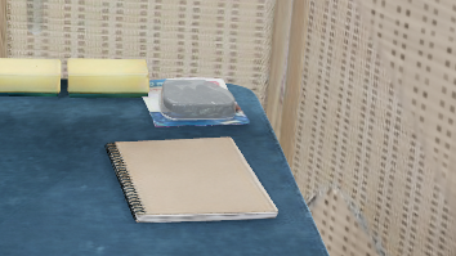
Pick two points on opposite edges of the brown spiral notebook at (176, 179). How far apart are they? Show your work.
Real size ≈ 15.7 cm
Edges: (118, 182), (257, 177)
Size in the image = √((257 − 118)² + (182 − 177)²) = 139 px
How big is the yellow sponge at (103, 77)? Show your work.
Real size ≈ 10.7 cm
Edges: (68, 77), (149, 77)
Size in the image = 149 − 68 = 81 px
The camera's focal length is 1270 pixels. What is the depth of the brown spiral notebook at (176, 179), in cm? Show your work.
Distance = focal length × real size / size in the image = 1270 × 15.7 / 139 = 143.4 cm
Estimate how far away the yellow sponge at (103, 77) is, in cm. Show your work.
Distance = focal length × real size / size in the image = 1270 × 10.7 / 81 = 167.8 cm
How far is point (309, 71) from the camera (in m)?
2.033
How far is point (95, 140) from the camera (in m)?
1.544
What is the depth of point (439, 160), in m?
1.738
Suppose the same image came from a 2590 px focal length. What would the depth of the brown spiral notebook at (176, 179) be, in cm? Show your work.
Distance = focal length × real size / size in the image = 2590 × 15.7 / 139 = 292.5 cm
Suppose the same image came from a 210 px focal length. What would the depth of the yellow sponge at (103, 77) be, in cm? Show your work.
Distance = focal length × real size / size in the image = 210 × 10.7 / 81 = 27.7 cm
